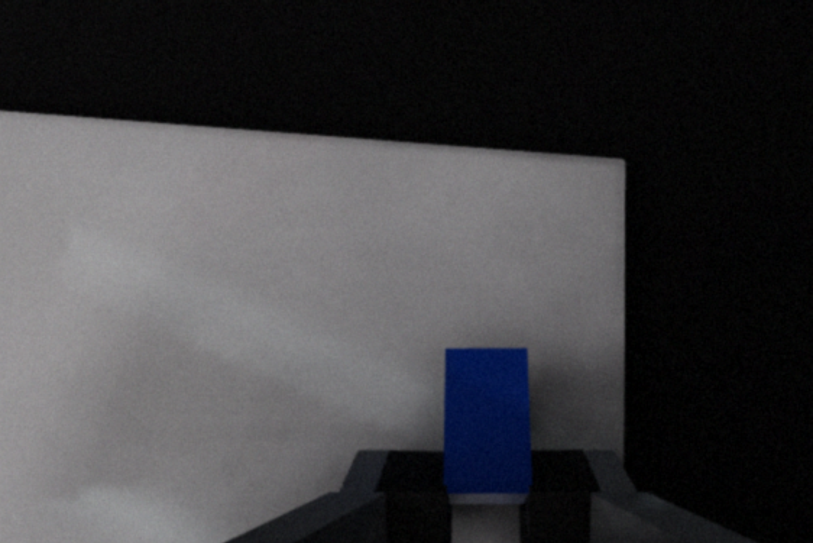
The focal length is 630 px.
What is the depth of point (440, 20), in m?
0.16
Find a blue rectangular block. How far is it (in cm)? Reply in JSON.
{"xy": [483, 436], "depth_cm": 8.8}
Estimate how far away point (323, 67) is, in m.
0.15
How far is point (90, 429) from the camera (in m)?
0.12
